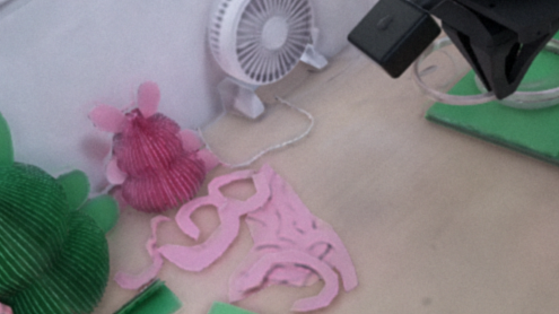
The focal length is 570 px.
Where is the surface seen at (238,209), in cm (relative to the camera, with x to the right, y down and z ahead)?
(-3.6, 4.6, 50.5)

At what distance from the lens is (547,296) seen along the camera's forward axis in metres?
0.40

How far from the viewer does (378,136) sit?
53.4 centimetres

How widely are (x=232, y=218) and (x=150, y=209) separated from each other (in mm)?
78

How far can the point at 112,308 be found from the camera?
0.47 metres

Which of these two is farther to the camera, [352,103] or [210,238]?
[352,103]

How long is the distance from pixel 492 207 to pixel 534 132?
0.08 m

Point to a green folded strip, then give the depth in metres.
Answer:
(147,311), 0.455 metres

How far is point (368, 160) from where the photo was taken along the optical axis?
20.32 inches

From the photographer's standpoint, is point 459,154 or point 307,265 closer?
point 307,265

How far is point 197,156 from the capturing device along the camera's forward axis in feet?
1.74

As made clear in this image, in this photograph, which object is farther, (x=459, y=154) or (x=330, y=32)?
(x=330, y=32)

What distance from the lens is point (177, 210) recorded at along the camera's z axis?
0.53 m

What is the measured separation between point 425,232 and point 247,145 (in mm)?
194

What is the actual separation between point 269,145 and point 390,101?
4.85 inches

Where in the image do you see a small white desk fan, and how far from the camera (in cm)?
[268, 32], 55.5 cm

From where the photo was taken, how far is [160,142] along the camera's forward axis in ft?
1.64

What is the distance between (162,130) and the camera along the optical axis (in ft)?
1.64

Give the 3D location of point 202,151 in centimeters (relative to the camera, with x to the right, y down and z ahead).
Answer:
(-7.2, -0.5, 53.4)
